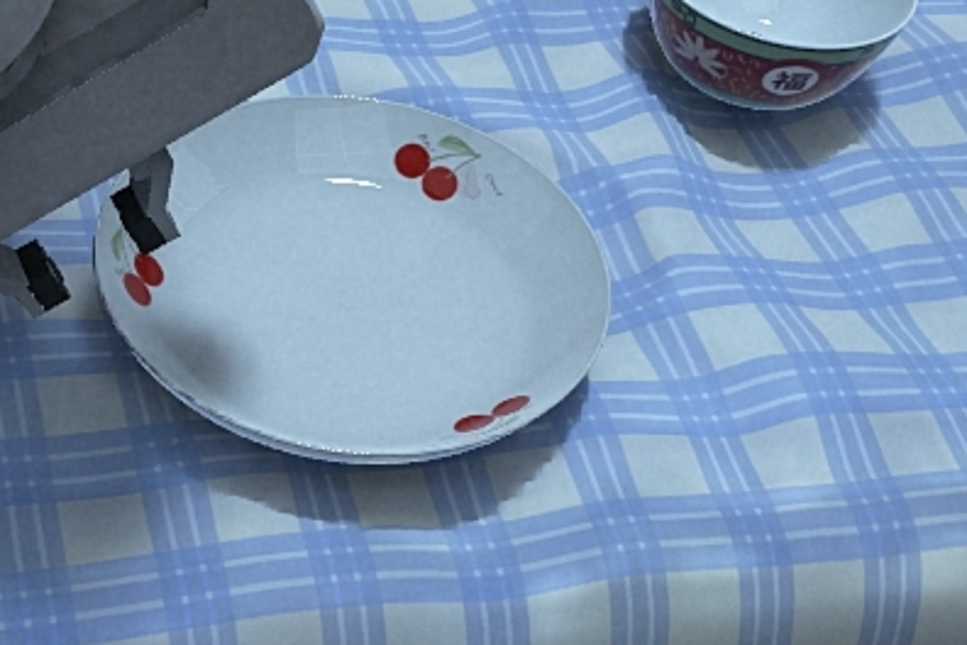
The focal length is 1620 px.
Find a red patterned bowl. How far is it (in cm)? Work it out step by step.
Position in the image: (736, 8)
Endpoints: (649, 1), (917, 1)
Size in the image = 917 - 649 = 268 px
True size ≈ 11.5 cm
Distance from the camera = focal length * true size / size in the image = 1620 * 11.5 / 268 = 69.5 cm
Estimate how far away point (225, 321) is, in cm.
60.5
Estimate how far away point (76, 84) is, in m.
0.47
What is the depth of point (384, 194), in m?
0.66
